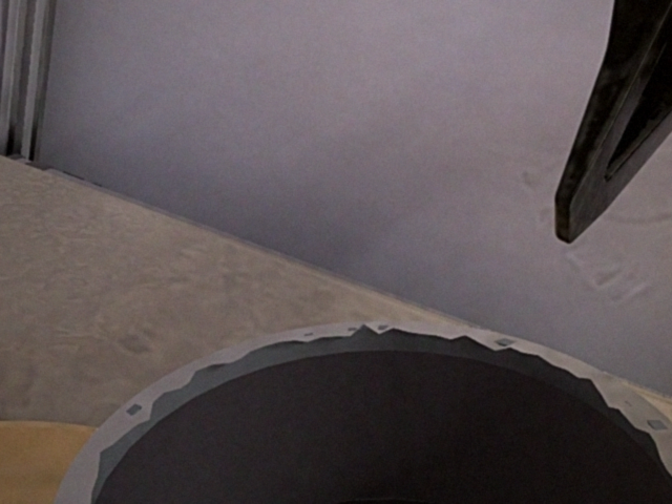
Can you tell me whether point <449, 311> or point <395, 497> is closer to the camera?
1) point <449, 311> 2) point <395, 497>
Answer: 2) point <395, 497>
Can you tell me whether point <524, 217> or point <92, 381> is closer to the camera?
1) point <524, 217> 2) point <92, 381>
Answer: 2) point <92, 381>
Can you tell me whether point <161, 0> or point <113, 371> is closer to the camera?
1) point <161, 0> 2) point <113, 371>
Answer: 2) point <113, 371>
Distance from camera to point <579, 101>: does it exceed 98 centimeters?
1) Yes 2) No
Answer: 2) No
I'd like to know the distance between point <579, 101> and point <449, 311>.
1) 20.2 centimeters 2) 11.9 centimeters
Answer: 1) 20.2 centimeters
